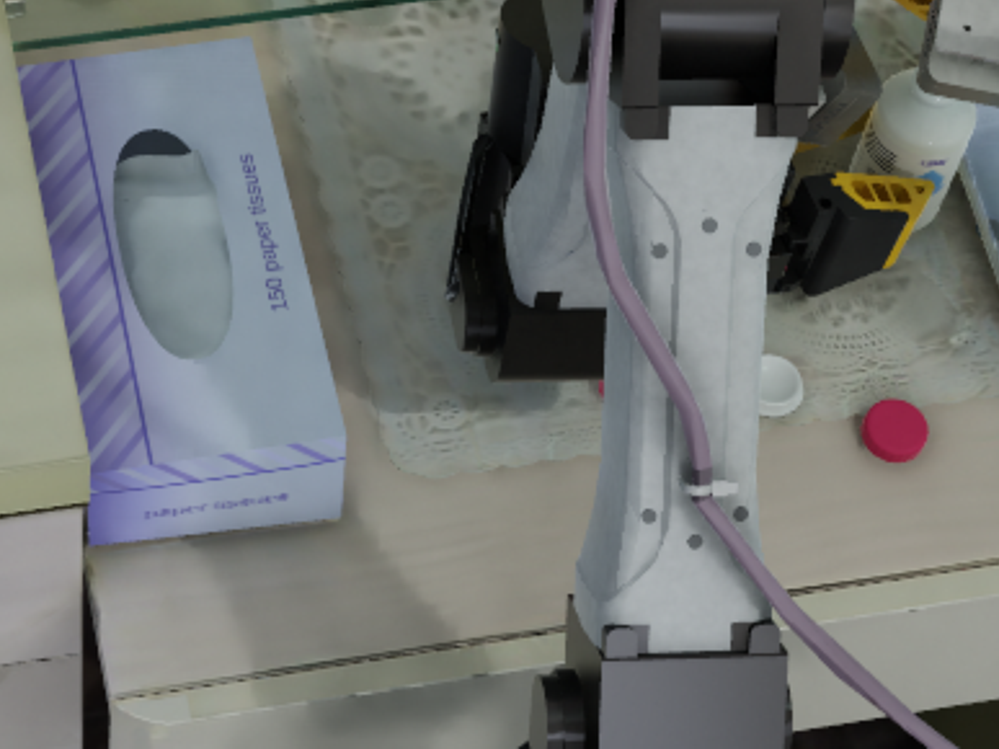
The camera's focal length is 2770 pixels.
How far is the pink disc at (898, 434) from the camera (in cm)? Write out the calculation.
Real span ≈ 2.8 cm
Opposite edges: (872, 408), (918, 454)
Span in the image = √((918 − 872)² + (454 − 408)²) = 65 px
Distance = focal length × real span / span in the image = 2770 × 2.8 / 65 = 119.3 cm
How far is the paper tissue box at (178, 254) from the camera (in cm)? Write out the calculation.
Real span ≈ 4.5 cm
Opposite edges: (124, 266), (226, 245)
Span in the image = √((226 − 124)² + (266 − 245)²) = 104 px
Distance = focal length × real span / span in the image = 2770 × 4.5 / 104 = 119.9 cm
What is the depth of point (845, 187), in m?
1.202
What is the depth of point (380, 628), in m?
1.158
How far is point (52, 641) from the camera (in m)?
1.204
